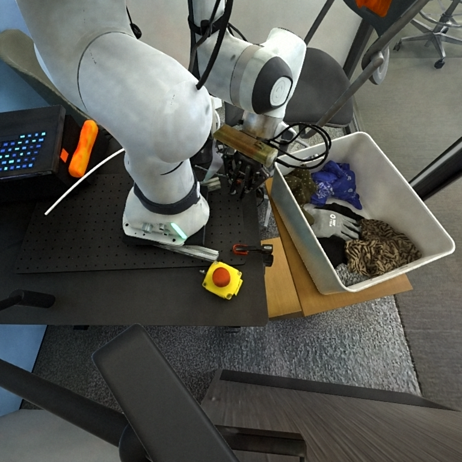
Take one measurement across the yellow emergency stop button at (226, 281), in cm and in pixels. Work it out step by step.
Real size ≈ 10.3 cm
Endpoints: (202, 270), (239, 288)
Size in pixels = √((239 - 202)² + (288 - 270)²) = 41 px
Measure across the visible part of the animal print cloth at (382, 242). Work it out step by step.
Real size ≈ 18.0 cm
Endpoints: (346, 258), (403, 233)
Size in pixels = √((403 - 346)² + (258 - 233)²) = 62 px
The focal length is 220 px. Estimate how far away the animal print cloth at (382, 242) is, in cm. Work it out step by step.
Depth = focal length · real size / size in pixels = 220 · 18.0 / 62 = 63.9 cm
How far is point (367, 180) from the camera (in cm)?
67.6
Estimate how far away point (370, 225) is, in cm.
63.8
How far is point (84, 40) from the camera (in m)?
0.228
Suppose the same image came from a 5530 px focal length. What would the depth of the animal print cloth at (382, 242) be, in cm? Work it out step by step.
Depth = focal length · real size / size in pixels = 5530 · 18.0 / 62 = 1605.5 cm
